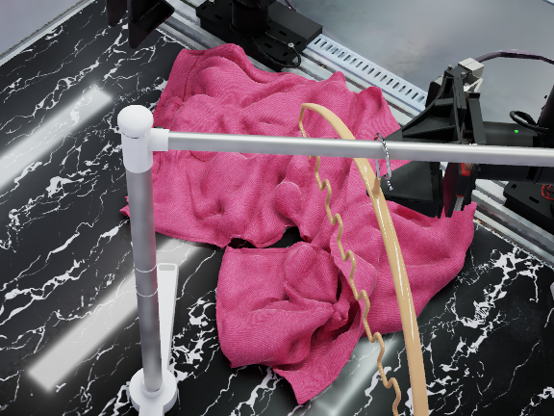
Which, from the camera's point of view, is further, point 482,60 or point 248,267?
point 248,267

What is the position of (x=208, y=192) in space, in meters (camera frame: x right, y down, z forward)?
(-0.102, -0.023, 1.288)

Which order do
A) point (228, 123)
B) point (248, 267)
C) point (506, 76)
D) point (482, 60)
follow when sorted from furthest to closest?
1. point (506, 76)
2. point (228, 123)
3. point (248, 267)
4. point (482, 60)

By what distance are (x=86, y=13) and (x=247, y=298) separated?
2.153 ft

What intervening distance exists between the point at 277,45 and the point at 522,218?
0.489 m

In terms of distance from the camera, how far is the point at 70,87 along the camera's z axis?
4.701 feet

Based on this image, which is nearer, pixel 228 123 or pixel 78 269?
pixel 78 269

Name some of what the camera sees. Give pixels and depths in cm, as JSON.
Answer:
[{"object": "orange hanger", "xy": [407, 300], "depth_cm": 74.3}]

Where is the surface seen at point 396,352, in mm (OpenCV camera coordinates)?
(158, 192, 1163)

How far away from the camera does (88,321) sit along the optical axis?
117.2 centimetres

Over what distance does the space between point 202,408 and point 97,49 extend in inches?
26.96

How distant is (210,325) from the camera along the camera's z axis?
117.5 centimetres

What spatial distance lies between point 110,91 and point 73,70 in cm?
8.2

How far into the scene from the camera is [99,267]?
4.017 feet

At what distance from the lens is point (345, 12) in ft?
5.144

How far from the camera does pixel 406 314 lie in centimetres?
73.9

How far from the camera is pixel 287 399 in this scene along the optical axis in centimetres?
111.6

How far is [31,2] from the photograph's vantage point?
1.507m
